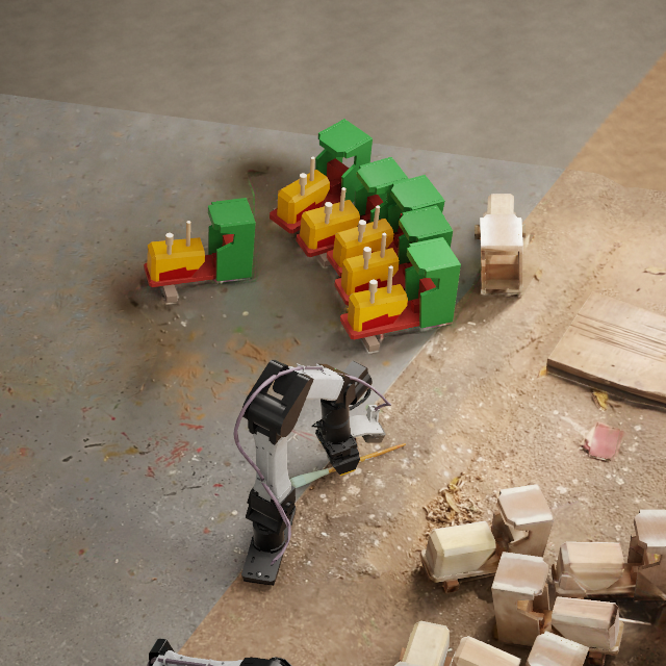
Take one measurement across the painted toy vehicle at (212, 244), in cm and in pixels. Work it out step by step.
Actual size ≈ 28.1 cm
Edges: (143, 268), (254, 231)
Size in pixels = √((254 - 143)² + (268 - 231)²) = 117 px
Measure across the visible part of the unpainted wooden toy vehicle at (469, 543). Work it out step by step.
Actual size ≈ 28.7 cm
Edges: (421, 563), (551, 512)
Size in pixels = √((551 - 421)² + (563 - 512)²) = 140 px
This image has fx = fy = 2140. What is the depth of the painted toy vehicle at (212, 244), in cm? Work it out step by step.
Depth = focal length · actual size / size in pixels = 2140 · 28.1 / 117 = 514.0 cm
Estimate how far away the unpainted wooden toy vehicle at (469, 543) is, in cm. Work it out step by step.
Depth = focal length · actual size / size in pixels = 2140 · 28.7 / 140 = 438.7 cm
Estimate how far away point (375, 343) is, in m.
4.72
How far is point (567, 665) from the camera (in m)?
4.01
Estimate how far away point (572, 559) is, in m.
4.26
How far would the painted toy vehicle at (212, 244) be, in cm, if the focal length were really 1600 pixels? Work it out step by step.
Depth = focal length · actual size / size in pixels = 1600 · 28.1 / 117 = 384.3 cm
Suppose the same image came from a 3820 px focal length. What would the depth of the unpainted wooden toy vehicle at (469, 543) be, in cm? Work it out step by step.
Depth = focal length · actual size / size in pixels = 3820 · 28.7 / 140 = 783.1 cm
